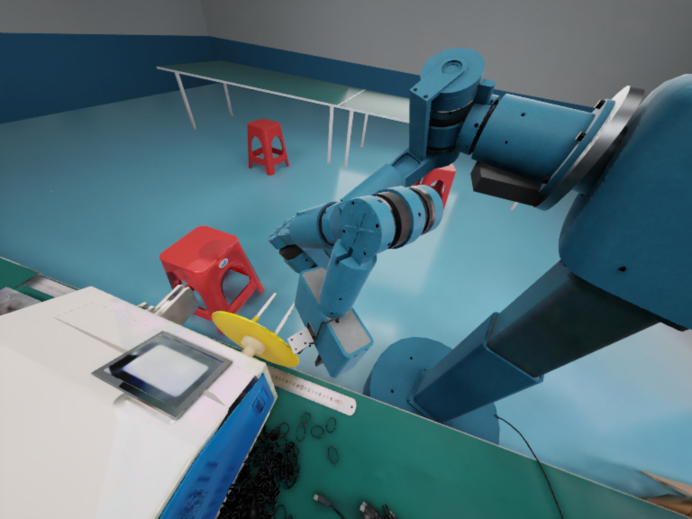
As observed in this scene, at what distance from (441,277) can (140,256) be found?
2.352m

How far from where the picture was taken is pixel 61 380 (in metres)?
0.292

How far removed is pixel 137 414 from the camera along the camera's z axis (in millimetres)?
279

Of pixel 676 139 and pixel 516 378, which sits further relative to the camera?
pixel 516 378

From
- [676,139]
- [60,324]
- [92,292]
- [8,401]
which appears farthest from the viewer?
[92,292]

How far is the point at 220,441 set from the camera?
311 millimetres

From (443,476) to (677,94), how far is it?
70.2cm

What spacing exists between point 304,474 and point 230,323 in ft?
1.133

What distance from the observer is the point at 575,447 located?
1176 mm

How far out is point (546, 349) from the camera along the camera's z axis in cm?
48.4

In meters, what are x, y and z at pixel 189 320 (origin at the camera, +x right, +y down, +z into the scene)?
(-0.969, 0.377, 1.413)

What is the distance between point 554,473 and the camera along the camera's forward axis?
51.1cm

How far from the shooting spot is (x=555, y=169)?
13.38 inches

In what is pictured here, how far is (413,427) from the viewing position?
1.777 ft

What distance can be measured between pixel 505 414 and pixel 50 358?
173.5 centimetres

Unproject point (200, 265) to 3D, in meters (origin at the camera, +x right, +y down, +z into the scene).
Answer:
(-0.703, 0.028, 1.102)

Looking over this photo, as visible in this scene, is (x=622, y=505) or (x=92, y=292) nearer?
(x=92, y=292)
